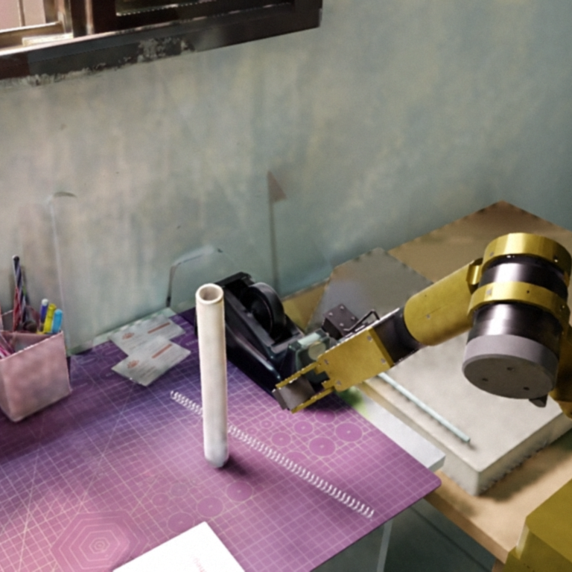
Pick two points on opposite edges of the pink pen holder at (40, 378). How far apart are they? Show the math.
Physical size ~ 12.9 cm
Opposite edges: (11, 310), (33, 413)
Size in pixels = sqrt((33 - 11)**2 + (413 - 310)**2) = 105 px
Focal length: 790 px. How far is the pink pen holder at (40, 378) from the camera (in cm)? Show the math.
Depth = focal length * physical size / size in pixels = 790 * 12.9 / 105 = 97.1 cm
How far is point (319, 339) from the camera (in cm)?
96.2
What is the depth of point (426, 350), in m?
1.139
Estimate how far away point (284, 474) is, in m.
0.897
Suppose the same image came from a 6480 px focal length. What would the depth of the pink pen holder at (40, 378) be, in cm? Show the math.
Depth = focal length * physical size / size in pixels = 6480 * 12.9 / 105 = 796.1 cm
